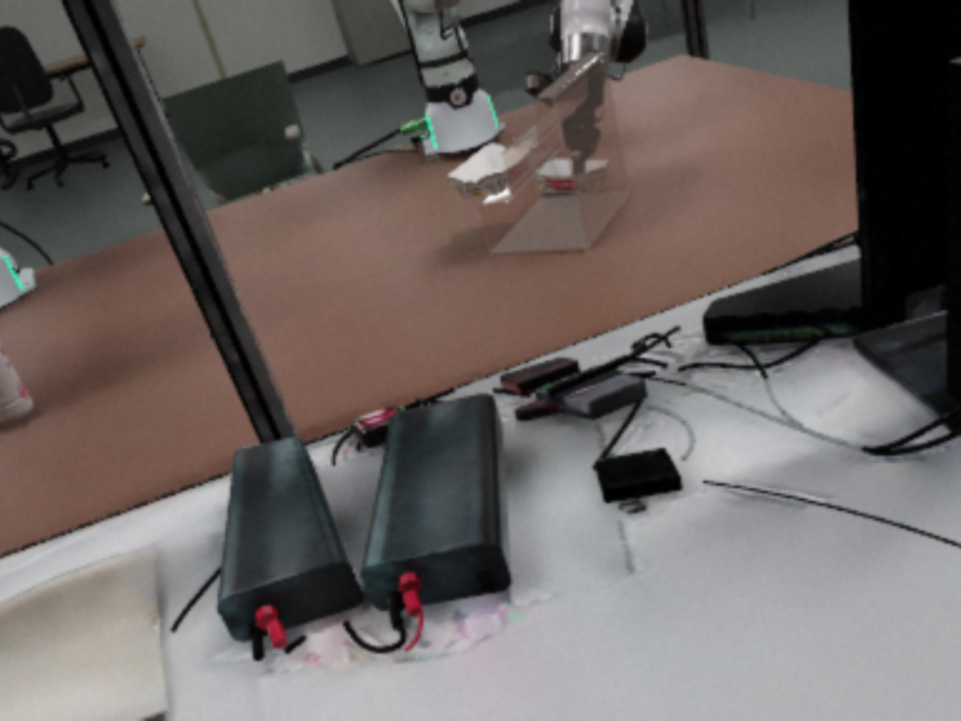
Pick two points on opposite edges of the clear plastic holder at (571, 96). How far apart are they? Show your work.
Real size: about 23.6 cm
Edge pixels: (535, 97), (564, 249)
Apparent size = sqrt((564 - 535)^2 + (249 - 97)^2) = 155 px
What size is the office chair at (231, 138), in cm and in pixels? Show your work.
Real size: about 38.7 cm
Edge pixels: (188, 153), (300, 117)
Apparent size = sqrt((300 - 188)^2 + (153 - 117)^2) = 118 px
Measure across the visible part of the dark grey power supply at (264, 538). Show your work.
Real size: about 10.2 cm
Edge pixels: (223, 552), (332, 517)
Apparent size = sqrt((332 - 223)^2 + (552 - 517)^2) = 114 px
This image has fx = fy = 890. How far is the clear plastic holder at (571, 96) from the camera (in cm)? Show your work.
Depth = focal length * real size / apparent size = 890 * 23.6 / 155 = 135.5 cm
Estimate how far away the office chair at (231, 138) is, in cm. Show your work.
Depth = focal length * real size / apparent size = 890 * 38.7 / 118 = 291.9 cm
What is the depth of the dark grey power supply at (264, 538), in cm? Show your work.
Depth = focal length * real size / apparent size = 890 * 10.2 / 114 = 79.6 cm
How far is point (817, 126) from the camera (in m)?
1.55
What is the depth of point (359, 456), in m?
0.99
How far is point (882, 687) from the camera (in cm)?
58.9
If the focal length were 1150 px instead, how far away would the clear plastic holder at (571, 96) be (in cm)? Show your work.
Depth = focal length * real size / apparent size = 1150 * 23.6 / 155 = 175.1 cm
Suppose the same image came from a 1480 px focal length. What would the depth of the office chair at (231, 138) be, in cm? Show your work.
Depth = focal length * real size / apparent size = 1480 * 38.7 / 118 = 485.4 cm
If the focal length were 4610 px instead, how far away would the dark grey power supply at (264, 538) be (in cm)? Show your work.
Depth = focal length * real size / apparent size = 4610 * 10.2 / 114 = 412.5 cm
